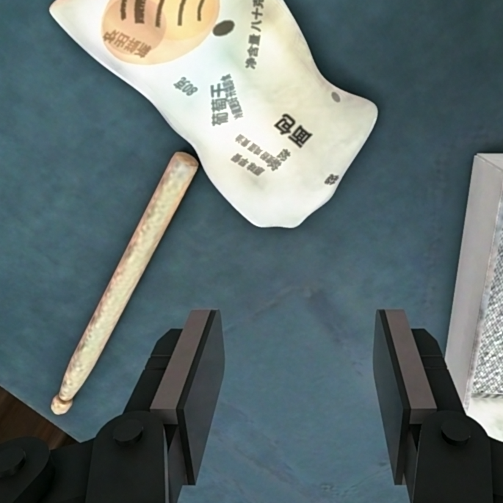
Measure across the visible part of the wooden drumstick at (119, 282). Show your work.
True size ~ 1.5 cm
Edges: (111, 278), (133, 289)
Size in the image = sqrt((133 - 111)**2 + (289 - 278)**2) = 25 px
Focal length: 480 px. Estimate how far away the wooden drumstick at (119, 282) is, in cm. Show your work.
Distance = focal length * true size / size in the image = 480 * 1.5 / 25 = 28.8 cm
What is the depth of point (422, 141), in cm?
28.7
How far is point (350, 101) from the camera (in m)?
0.258
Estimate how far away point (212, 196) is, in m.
0.302
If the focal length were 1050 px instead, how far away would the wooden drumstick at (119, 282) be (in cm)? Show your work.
Distance = focal length * true size / size in the image = 1050 * 1.5 / 25 = 63.0 cm
